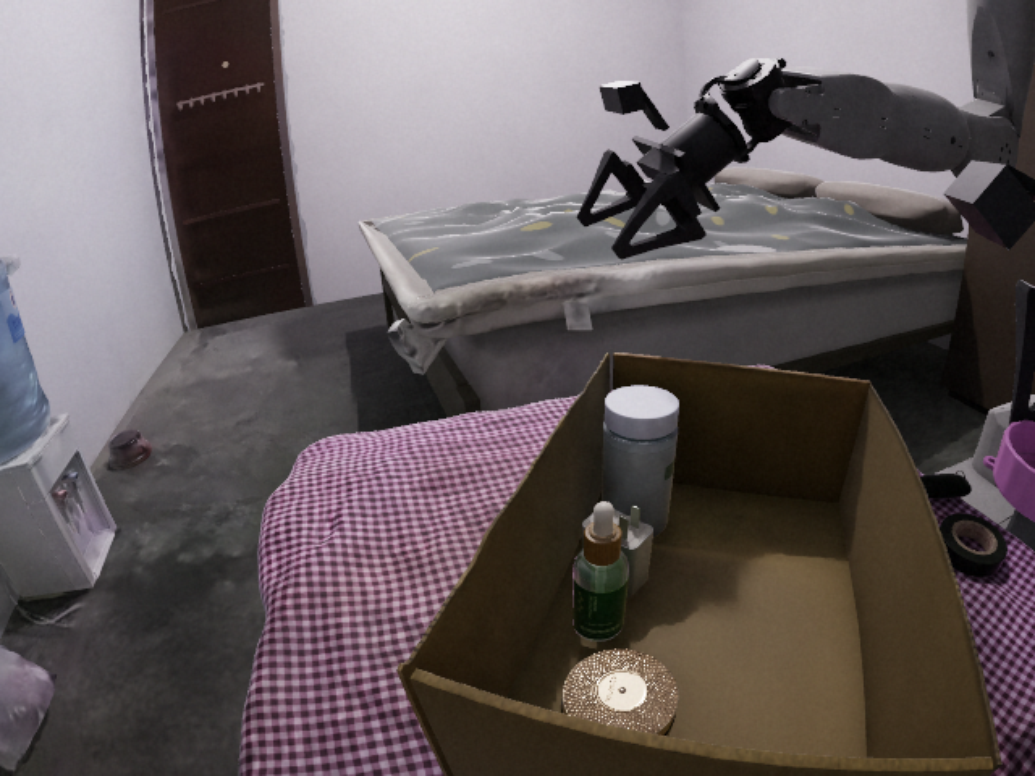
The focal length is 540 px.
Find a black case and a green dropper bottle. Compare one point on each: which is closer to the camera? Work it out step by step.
Black case: at (961, 489), depth ≈ 34.9 cm
Green dropper bottle: at (595, 584), depth ≈ 26.4 cm
Depths: 26.4 < 34.9
Closer to the camera: green dropper bottle
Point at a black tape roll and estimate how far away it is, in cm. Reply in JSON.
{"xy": [964, 522], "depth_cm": 30.9}
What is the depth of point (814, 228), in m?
1.269
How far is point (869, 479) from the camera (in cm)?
30.7
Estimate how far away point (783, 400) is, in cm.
36.2
